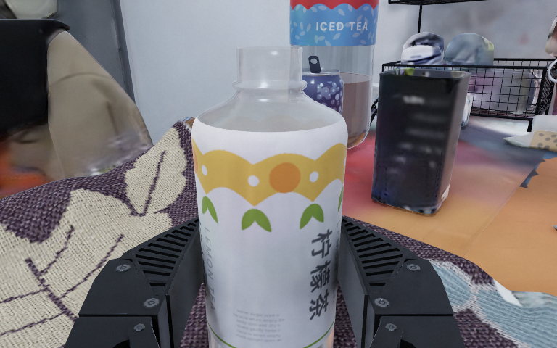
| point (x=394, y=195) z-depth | 366 millimeters |
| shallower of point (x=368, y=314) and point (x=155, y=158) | point (x=368, y=314) |
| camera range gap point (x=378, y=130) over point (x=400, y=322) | 246 millimeters |
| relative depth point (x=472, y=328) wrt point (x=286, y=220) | 83 millimeters |
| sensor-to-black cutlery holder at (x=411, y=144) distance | 343 millimeters |
